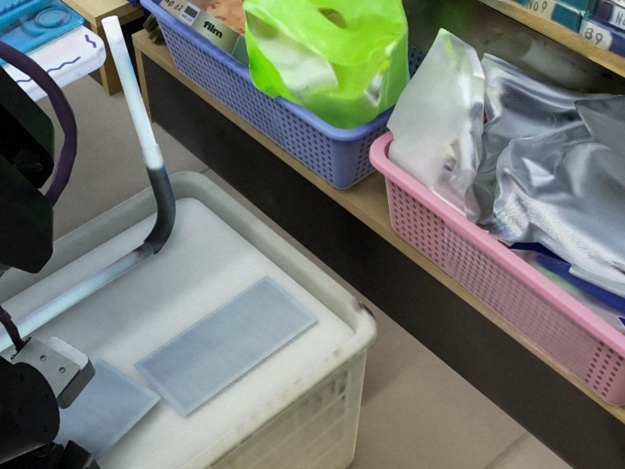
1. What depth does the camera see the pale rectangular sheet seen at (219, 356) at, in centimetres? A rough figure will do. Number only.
86
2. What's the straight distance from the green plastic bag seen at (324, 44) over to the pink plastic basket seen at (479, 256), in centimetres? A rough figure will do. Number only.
28
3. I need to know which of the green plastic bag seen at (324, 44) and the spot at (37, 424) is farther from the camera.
green plastic bag seen at (324, 44)
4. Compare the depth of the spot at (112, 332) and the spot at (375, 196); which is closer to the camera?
spot at (112, 332)
